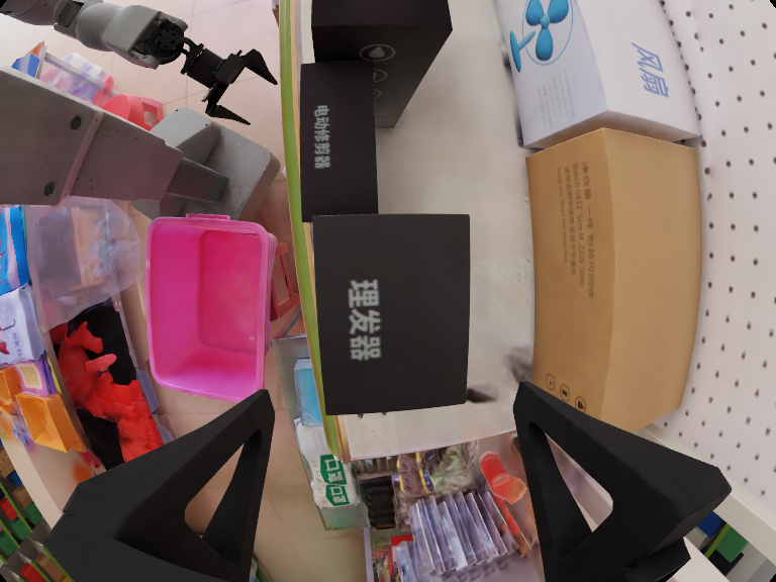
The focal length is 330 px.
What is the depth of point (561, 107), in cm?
21.9
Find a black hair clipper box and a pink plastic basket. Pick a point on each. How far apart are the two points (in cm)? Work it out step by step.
Black hair clipper box: at (377, 263), depth ~ 12.4 cm
Pink plastic basket: at (205, 334), depth ~ 115.7 cm
Difference in the image plane ~ 73.6 cm
Depth difference = 115.7 - 12.4 = 103.3 cm
Total distance = sqrt(difference in the image plane**2 + depth difference**2) = sqrt(73.6**2 + 103.3**2) = 126.8 cm
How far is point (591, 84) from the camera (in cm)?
17.5
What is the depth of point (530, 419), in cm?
9.5
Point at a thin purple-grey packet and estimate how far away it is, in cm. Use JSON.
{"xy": [483, 528], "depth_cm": 35.2}
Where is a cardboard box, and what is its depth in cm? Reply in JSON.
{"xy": [616, 351], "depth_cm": 20.8}
